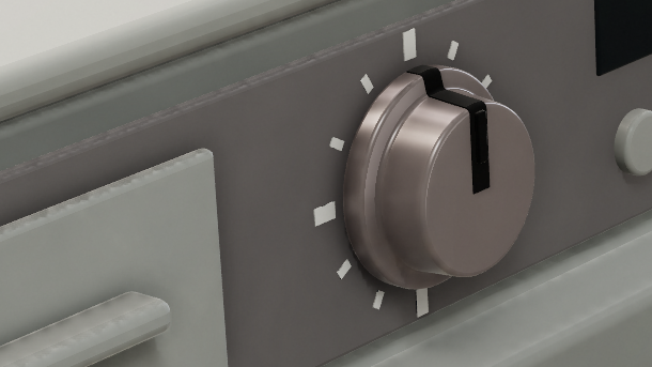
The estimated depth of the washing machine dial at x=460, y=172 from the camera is 27 inches.
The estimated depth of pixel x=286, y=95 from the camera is 27 inches.
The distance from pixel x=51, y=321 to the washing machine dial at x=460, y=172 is 4 inches.
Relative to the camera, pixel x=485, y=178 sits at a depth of 27 inches.
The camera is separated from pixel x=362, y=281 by 28 inches.
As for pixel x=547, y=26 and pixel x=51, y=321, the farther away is pixel x=547, y=26.
